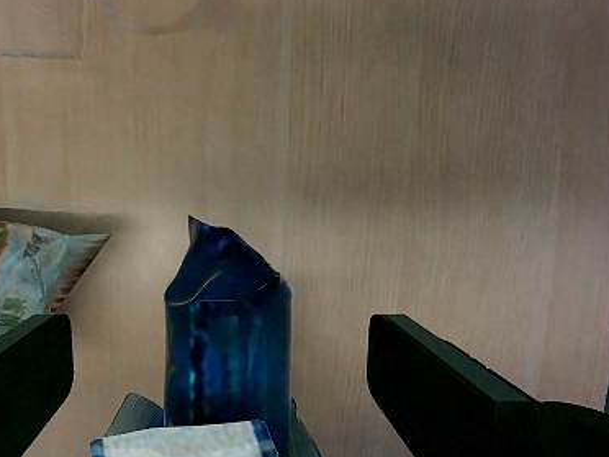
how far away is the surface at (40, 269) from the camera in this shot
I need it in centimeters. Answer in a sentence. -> The range from the camera to the surface at (40, 269) is 15.6 centimeters.
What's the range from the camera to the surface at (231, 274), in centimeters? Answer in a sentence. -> The surface at (231, 274) sits 9.6 centimeters from the camera.
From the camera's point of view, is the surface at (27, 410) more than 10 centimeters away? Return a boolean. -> false
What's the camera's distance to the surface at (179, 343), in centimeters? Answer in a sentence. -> The surface at (179, 343) appears at a camera distance of 9.4 centimeters.
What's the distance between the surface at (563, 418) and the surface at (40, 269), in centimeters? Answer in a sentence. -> A straight line from the surface at (563, 418) to the surface at (40, 269) would be 21.1 centimeters long.
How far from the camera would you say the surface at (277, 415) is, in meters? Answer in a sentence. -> Looking through the camera, the surface at (277, 415) is about 0.102 meters away.
